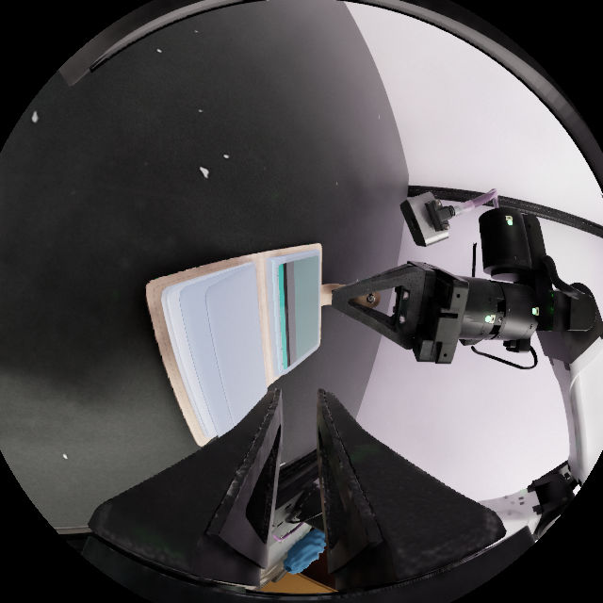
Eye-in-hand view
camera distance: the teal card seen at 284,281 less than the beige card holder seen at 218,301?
Nope.
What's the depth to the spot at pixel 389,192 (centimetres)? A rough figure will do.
Around 40 centimetres.
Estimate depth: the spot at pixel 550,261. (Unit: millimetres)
About 117 millimetres.
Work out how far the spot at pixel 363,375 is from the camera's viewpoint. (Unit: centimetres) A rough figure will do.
Looks like 45 centimetres.
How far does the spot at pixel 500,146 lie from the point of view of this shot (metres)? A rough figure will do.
I'd say 0.32 metres.
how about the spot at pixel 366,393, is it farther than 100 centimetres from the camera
Nope.
